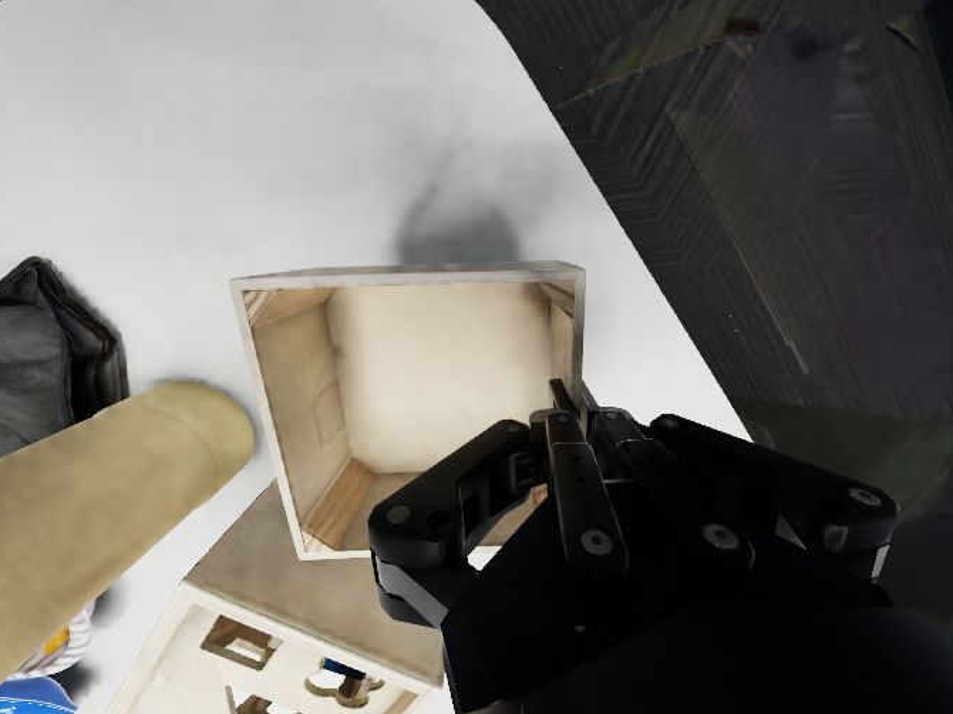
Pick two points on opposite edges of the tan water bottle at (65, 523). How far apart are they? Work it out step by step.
Physical size ≈ 8.5 cm
Opposite edges: (5, 456), (115, 580)
Size in the image = √((115 - 5)² + (580 - 456)²) = 166 px
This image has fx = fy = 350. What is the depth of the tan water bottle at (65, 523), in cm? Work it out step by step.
Depth = focal length × physical size / size in the image = 350 × 8.5 / 166 = 17.9 cm
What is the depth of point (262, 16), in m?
0.21
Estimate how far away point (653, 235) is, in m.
0.97
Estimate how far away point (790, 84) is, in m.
0.87
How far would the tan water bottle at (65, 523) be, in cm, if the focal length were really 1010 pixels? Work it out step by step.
Depth = focal length × physical size / size in the image = 1010 × 8.5 / 166 = 51.7 cm
